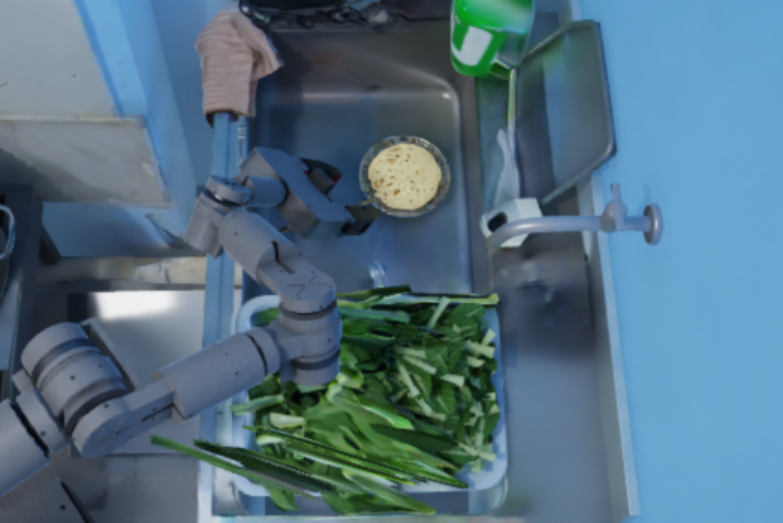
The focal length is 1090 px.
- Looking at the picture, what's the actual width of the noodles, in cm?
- Somewhere near 13 centimeters.
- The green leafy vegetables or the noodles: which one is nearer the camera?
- The green leafy vegetables, by the look of it.
